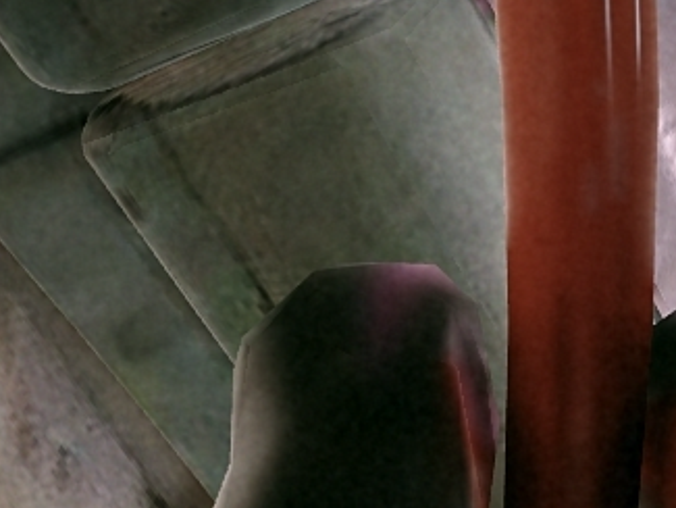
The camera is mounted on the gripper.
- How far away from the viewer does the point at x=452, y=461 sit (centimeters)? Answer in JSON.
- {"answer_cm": 7.1}
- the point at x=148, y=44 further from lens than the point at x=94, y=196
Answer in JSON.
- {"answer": false}
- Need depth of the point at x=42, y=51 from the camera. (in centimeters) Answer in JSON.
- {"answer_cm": 93.0}
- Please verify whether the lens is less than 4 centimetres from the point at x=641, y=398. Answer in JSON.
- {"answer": false}
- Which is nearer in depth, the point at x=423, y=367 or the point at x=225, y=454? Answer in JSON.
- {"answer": "point at x=423, y=367"}
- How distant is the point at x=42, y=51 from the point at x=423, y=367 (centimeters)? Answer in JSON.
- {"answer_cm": 87.8}
